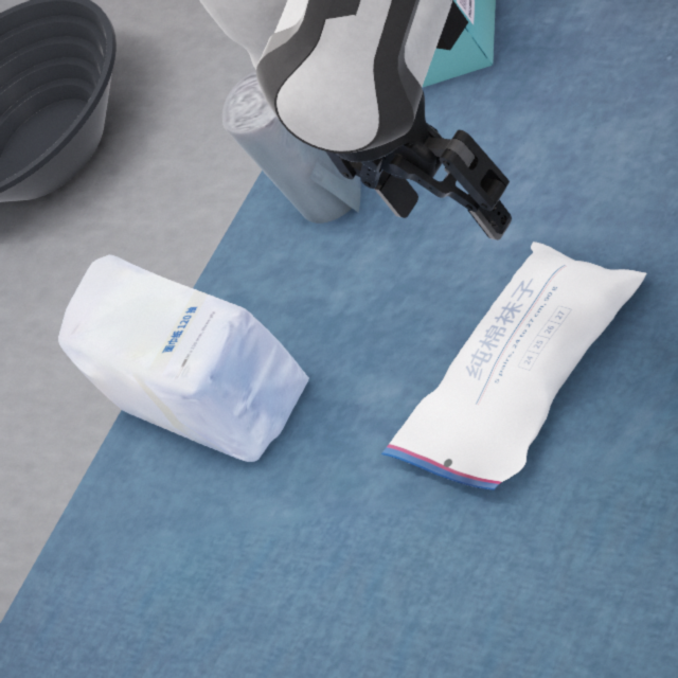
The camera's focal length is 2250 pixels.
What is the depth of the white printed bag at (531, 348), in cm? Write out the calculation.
Physical size ≈ 20.1 cm
Endpoints: (440, 476), (593, 263)
Apparent size = √((593 − 440)² + (476 − 263)²) = 262 px
Depth = focal length × physical size ÷ apparent size = 2250 × 20.1 ÷ 262 = 172.6 cm
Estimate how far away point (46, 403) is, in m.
3.181
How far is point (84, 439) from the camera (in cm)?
309.6
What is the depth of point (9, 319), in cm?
333.4
